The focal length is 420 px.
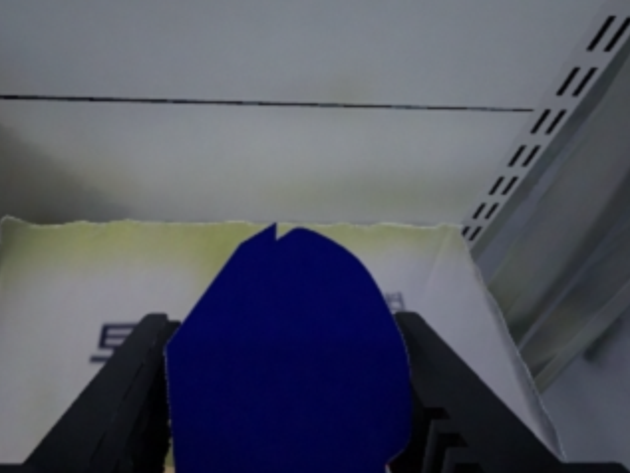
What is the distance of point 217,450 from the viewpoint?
40 mm

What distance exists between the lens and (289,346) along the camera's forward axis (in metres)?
0.049

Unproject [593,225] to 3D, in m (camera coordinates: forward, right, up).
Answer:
(0.374, 0.218, -0.001)

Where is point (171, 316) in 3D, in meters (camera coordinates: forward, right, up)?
(0.199, -0.074, -0.043)

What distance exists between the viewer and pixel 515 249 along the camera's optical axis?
431 mm

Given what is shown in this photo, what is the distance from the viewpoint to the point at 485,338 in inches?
9.02

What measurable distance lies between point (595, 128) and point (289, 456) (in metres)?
0.396

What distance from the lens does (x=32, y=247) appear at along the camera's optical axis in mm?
210

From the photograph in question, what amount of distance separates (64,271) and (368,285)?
0.204 m

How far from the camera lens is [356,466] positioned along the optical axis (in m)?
0.040

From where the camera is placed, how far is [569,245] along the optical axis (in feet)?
1.263

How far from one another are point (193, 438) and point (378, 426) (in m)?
0.020

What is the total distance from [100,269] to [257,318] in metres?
0.192

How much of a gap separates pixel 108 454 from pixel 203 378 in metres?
0.013

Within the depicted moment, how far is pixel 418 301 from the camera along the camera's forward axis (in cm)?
23.9

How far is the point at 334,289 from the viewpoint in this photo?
0.182ft

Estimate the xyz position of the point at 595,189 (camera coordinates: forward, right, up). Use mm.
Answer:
(355, 205, 25)
